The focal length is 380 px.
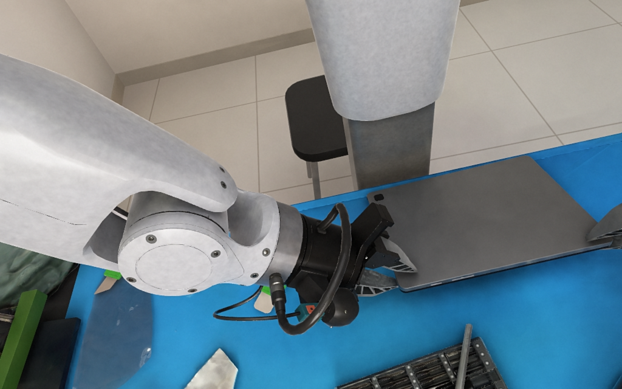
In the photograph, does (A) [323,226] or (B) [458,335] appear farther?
(B) [458,335]

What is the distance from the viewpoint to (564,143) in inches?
58.93

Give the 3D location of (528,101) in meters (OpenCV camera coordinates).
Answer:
(0.957, -0.407, 1.667)

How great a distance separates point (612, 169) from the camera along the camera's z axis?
0.499 m

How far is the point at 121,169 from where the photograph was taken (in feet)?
0.743

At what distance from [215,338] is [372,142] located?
1.084ft

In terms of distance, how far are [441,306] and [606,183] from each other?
0.277m

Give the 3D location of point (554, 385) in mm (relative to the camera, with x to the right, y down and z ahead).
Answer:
(236, 185, 367)

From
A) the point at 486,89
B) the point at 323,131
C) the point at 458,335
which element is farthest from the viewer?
the point at 486,89

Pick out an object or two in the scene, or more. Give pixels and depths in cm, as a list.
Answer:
- grey screwdriver (459,386): 36.0 cm

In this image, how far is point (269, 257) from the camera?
11.95 inches

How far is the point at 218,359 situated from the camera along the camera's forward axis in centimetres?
43.9

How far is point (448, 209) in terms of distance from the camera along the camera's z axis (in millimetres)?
480

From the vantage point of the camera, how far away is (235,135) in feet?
6.210

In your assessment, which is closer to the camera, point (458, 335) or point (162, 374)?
point (458, 335)

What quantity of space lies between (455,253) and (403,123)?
192 mm

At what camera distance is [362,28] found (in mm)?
390

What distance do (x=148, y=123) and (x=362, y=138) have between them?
1.067 feet
